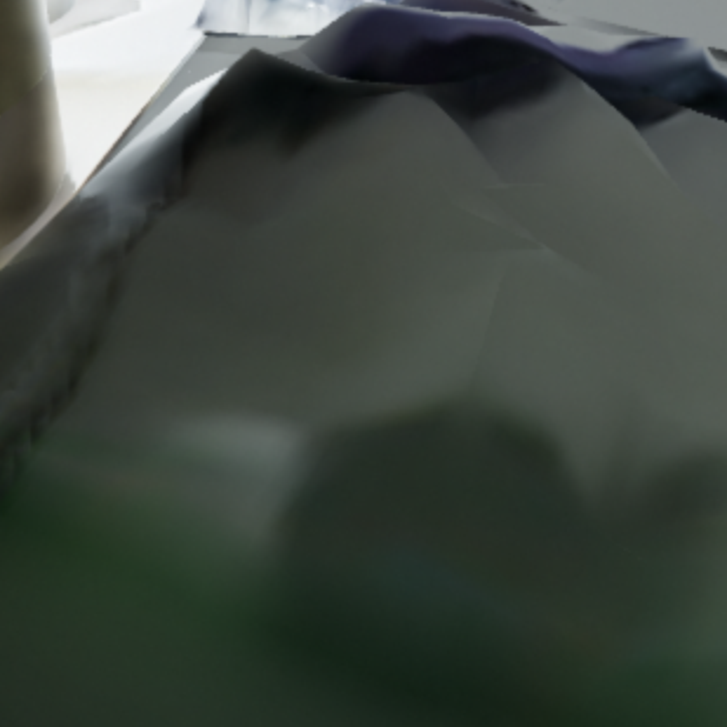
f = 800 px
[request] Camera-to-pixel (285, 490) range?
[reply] 4.8 inches
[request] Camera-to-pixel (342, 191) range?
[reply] 6.9 inches
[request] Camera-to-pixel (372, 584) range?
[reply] 4.3 inches
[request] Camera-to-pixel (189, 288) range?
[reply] 6.5 inches
